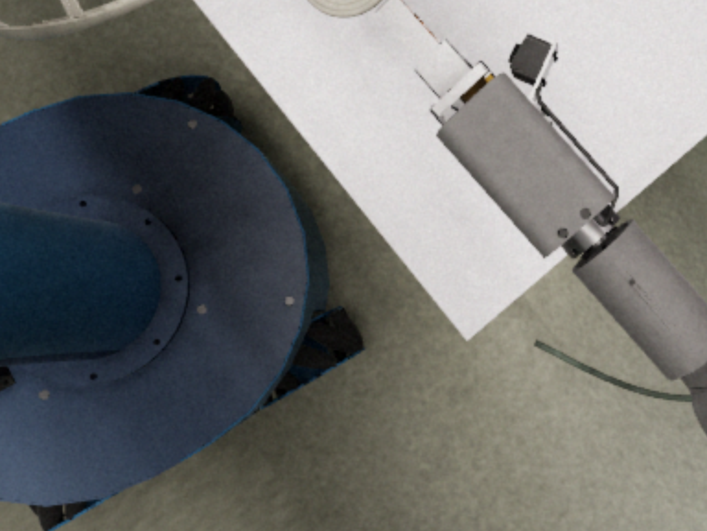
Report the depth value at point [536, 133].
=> Approx. 0.297 m.
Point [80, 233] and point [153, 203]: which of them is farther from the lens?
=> Point [153, 203].
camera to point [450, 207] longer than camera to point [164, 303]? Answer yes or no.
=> No.
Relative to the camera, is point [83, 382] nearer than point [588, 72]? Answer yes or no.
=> No.
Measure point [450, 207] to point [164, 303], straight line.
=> Approx. 0.522 m.
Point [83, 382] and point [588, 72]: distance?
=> Approx. 0.747 m.
